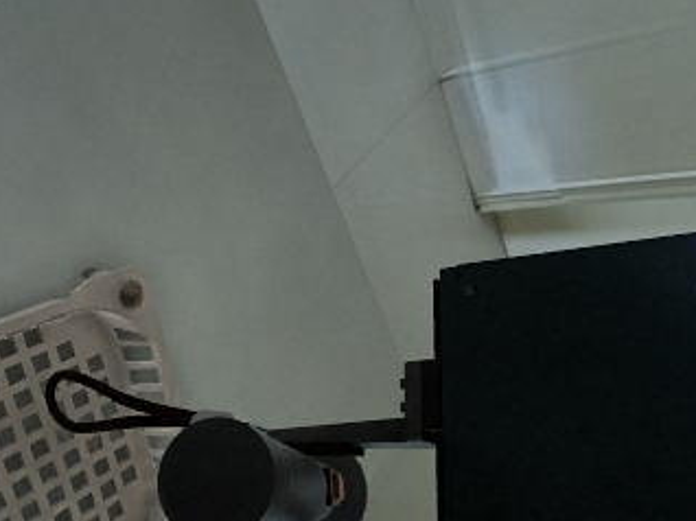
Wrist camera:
The picture puts the black cylinder at pixel column 233, row 482 at a depth of 14 cm.
The distance between the lens and the spot at pixel column 668, row 342 is 19 cm.
Measured in 3D, the distance from the spot at pixel column 563, row 395 to the black cylinder at pixel column 233, row 482 is 11 cm.
The Euclidean distance from the spot at pixel column 668, row 342 to the spot at pixel column 532, row 283 measures 4 cm.
